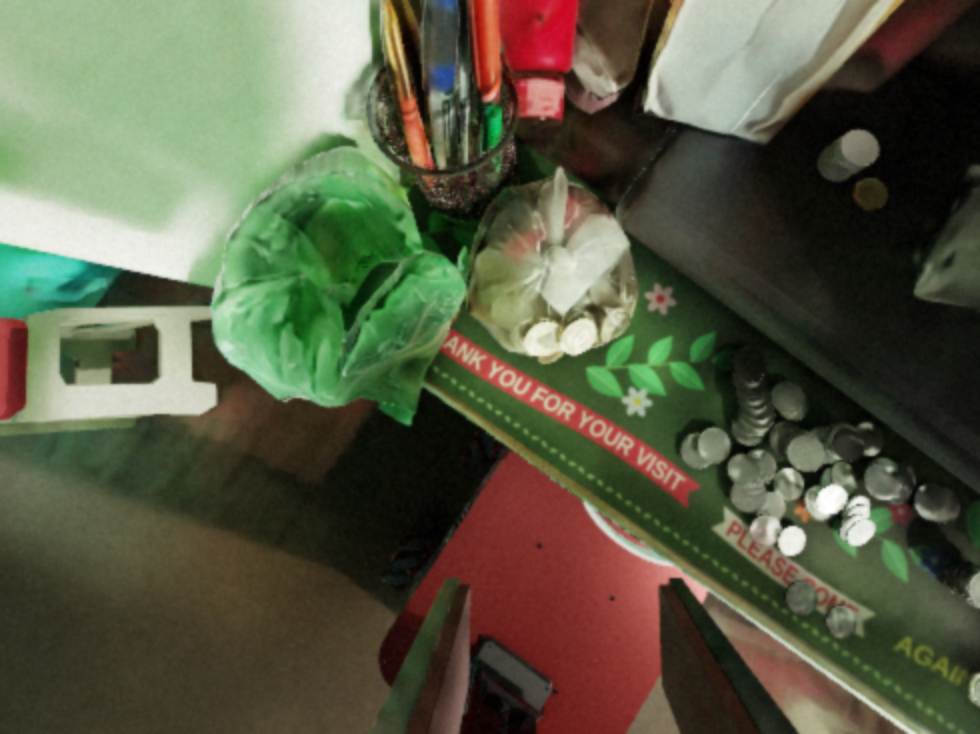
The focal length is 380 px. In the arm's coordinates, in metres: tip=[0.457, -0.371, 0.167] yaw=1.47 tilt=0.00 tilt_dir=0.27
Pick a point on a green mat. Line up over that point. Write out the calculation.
Green mat: pixel (669, 391)
Going straight down, the gripper lands at: (545, 451)
Gap right in the image ≈ 0.091 m
Gap up in the image ≈ 0.042 m
Image right, in the arm's axes = (cos(yaw), sin(yaw)) = (cos(1.47), sin(1.47)) = (0.101, 0.995)
Image up, in the arm's axes = (-sin(yaw), cos(yaw)) = (-0.995, 0.101)
Move = gap right × image right + gap up × image up = 0.091 × (0.101, 0.995) + 0.042 × (-0.995, 0.101) = (-0.033, 0.095) m
Goal = tip + move = (0.457, -0.371) + (-0.033, 0.095) = (0.424, -0.276) m
Length of the move = √((-0.033)² + 0.095²) = 0.101 m
Lined up before moving (within 0.02 m)? 0.101 ≥ 0.02, so no
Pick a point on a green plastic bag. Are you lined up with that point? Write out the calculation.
Green plastic bag: pixel (315, 323)
Going straight down, the gripper lands at: (545, 451)
Gap right in the image ≈ -0.115 m
Gap up in the image ≈ 0.085 m
Image right, in the arm's axes = (cos(yaw), sin(yaw)) = (cos(1.47), sin(1.47)) = (0.101, 0.995)
Image up, in the arm's axes = (-sin(yaw), cos(yaw)) = (-0.995, 0.101)
Move = gap right × image right + gap up × image up = -0.115 × (0.101, 0.995) + 0.085 × (-0.995, 0.101) = (-0.096, -0.106) m
Goal = tip + move = (0.457, -0.371) + (-0.096, -0.106) = (0.361, -0.477) m
Length of the move = √((-0.096)² + (-0.106)²) = 0.143 m
Lined up (within 0.02 m)? 0.143 ≥ 0.02, so no
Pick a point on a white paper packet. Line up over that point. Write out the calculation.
White paper packet: pixel (751, 51)
Going straight down, the gripper lands at: (545, 451)
Gap right in the image ≈ 0.110 m
Gap up in the image ≈ 0.232 m
Image right, in the arm's axes = (cos(yaw), sin(yaw)) = (cos(1.47), sin(1.47)) = (0.101, 0.995)
Image up, in the arm's axes = (-sin(yaw), cos(yaw)) = (-0.995, 0.101)
Move = gap right × image right + gap up × image up = 0.110 × (0.101, 0.995) + 0.232 × (-0.995, 0.101) = (-0.220, 0.133) m
Goal = tip + move = (0.457, -0.371) + (-0.220, 0.133) = (0.237, -0.238) m
Length of the move = √((-0.220)² + 0.133²) = 0.257 m
Lined up before moving (within 0.02 m)? 0.257 ≥ 0.02, so no
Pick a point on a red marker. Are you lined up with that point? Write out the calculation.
Red marker: pixel (483, 39)
Going straight down, the gripper lands at: (545, 451)
Gap right in the image ≈ -0.031 m
Gap up in the image ≈ 0.216 m
Image right, in the arm's axes = (cos(yaw), sin(yaw)) = (cos(1.47), sin(1.47)) = (0.101, 0.995)
Image up, in the arm's axes = (-sin(yaw), cos(yaw)) = (-0.995, 0.101)
Move = gap right × image right + gap up × image up = -0.031 × (0.101, 0.995) + 0.216 × (-0.995, 0.101) = (-0.218, -0.009) m
Goal = tip + move = (0.457, -0.371) + (-0.218, -0.009) = (0.239, -0.380) m
Length of the move = √((-0.218)² + (-0.009)²) = 0.218 m
Lined up (within 0.02 m)? 0.218 ≥ 0.02, so no
